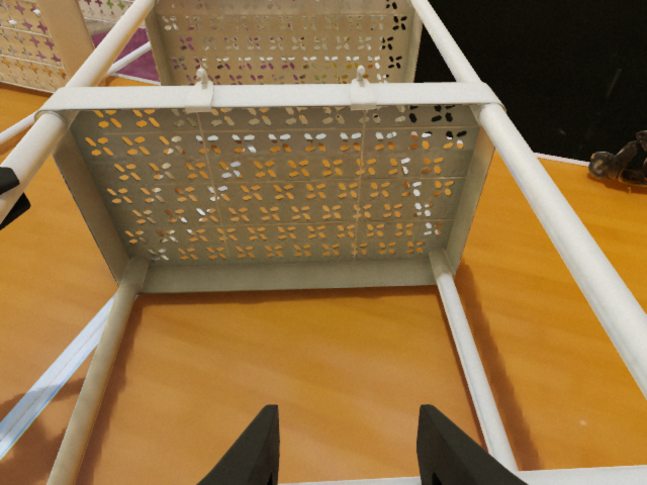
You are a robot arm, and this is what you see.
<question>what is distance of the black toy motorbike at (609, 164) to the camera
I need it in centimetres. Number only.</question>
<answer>54.3</answer>
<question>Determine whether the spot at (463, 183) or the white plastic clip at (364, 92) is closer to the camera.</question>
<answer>white plastic clip at (364, 92)</answer>
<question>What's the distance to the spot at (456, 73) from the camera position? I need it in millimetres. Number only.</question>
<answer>349</answer>
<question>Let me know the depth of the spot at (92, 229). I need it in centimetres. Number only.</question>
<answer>36.1</answer>
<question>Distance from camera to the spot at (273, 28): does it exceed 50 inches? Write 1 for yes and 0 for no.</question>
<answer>0</answer>
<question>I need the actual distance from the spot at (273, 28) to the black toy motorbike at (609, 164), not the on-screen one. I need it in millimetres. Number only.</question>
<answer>444</answer>
